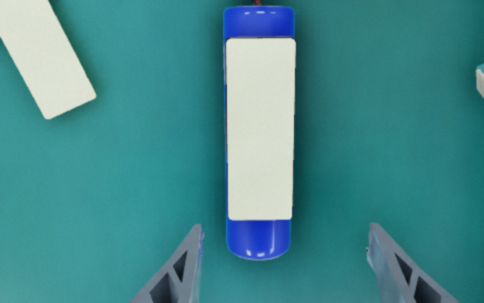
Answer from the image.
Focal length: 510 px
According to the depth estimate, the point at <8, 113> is 6 in from the camera.
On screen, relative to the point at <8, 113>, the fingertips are lower.
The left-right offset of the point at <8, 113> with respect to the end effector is 3 in to the left.
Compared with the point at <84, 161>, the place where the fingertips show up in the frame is lower.
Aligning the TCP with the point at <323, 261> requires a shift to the right.
